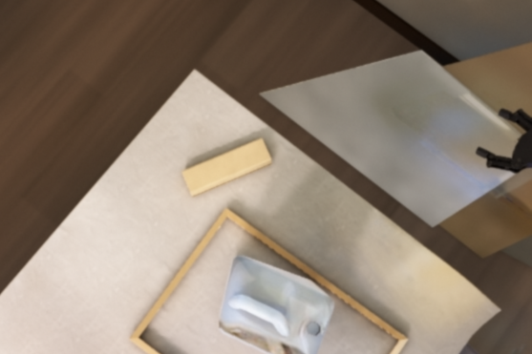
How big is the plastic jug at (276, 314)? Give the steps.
Real size ≈ 17.7 cm
Endpoints: (223, 295), (324, 332)
Size in pixels = sqrt((324 - 223)^2 + (332 - 295)^2) = 108 px
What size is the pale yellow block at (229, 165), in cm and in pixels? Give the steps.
Real size ≈ 17.3 cm
Endpoints: (187, 184), (267, 150)
Size in pixels = sqrt((267 - 187)^2 + (184 - 150)^2) = 87 px
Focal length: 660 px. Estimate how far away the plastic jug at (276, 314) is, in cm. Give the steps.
Depth = focal length * real size / size in pixels = 660 * 17.7 / 108 = 108.2 cm
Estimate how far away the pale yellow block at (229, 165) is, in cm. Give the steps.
Depth = focal length * real size / size in pixels = 660 * 17.3 / 87 = 131.2 cm
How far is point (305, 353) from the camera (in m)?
1.067
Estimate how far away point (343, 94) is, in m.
1.970
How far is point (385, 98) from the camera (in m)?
1.859
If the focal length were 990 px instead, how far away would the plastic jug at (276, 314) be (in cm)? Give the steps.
Depth = focal length * real size / size in pixels = 990 * 17.7 / 108 = 162.2 cm
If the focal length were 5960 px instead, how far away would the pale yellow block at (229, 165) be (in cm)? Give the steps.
Depth = focal length * real size / size in pixels = 5960 * 17.3 / 87 = 1185.1 cm
